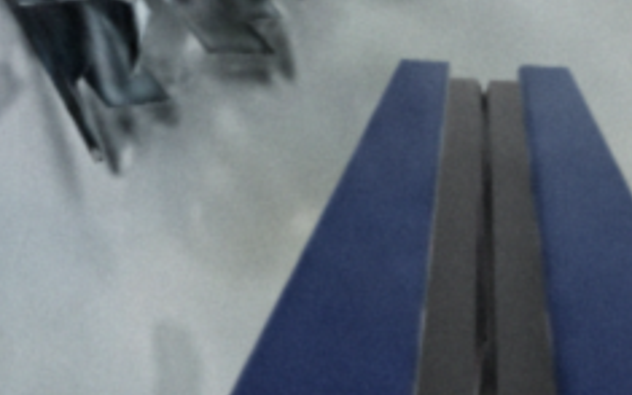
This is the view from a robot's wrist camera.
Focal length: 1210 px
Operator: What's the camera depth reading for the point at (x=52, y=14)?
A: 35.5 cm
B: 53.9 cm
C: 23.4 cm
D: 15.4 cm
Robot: D: 15.4 cm
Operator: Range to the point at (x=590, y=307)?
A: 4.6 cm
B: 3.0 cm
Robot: A: 4.6 cm
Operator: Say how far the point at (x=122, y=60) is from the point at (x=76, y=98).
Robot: 0.7 cm
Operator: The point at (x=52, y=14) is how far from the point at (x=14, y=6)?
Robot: 0.5 cm
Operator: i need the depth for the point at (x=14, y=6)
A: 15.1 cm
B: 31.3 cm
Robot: A: 15.1 cm
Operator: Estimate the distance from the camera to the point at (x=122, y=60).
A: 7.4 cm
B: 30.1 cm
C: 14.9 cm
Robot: C: 14.9 cm
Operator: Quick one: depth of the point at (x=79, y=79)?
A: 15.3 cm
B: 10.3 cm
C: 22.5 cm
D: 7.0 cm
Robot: A: 15.3 cm
